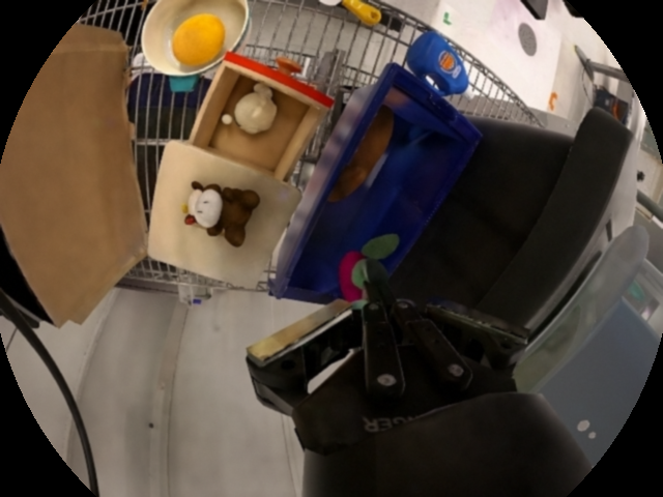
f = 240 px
- Camera-to-point 263,71 range, in centimeters? Roughly is fine. Just the number.
= 16
- From the camera's point of view, how much farther is the white toy located at 257,120 than the yellow ball located at 207,34, in centimeters? Roughly is fine. Just the number.
= 9
- Find the depth of the yellow handled toy knife located at 364,10. In centimeters, please. Roughly is fine. Just the number.
= 19
- Which of the brown toy located at 218,215 and point 140,372 is at the front, depth-wise?
= brown toy located at 218,215
- What is the distance between the white toy located at 257,120 and the yellow handled toy knife located at 364,10, measured point to point, in centimeters? Roughly is fine. Just the number.
= 20
- Is the separation between point 210,349 and the camera under 35cm? (Y/N)
= N
- Which one is deeper in the image, the blue detergent bottle located at 442,62 or point 335,317?
= blue detergent bottle located at 442,62
